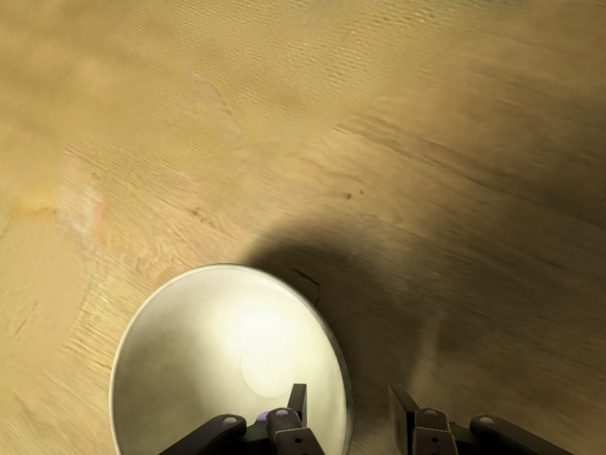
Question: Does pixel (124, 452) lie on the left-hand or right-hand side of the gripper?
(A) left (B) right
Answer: (A)

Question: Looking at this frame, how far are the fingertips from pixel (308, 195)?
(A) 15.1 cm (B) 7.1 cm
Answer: (A)

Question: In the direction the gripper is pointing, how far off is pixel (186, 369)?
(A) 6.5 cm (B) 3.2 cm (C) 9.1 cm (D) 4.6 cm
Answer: (A)

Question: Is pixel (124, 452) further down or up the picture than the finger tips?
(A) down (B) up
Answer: (A)

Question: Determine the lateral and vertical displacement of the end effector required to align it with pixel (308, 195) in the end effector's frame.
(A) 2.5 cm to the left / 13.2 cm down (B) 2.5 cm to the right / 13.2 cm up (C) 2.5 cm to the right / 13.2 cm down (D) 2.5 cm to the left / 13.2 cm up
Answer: (D)

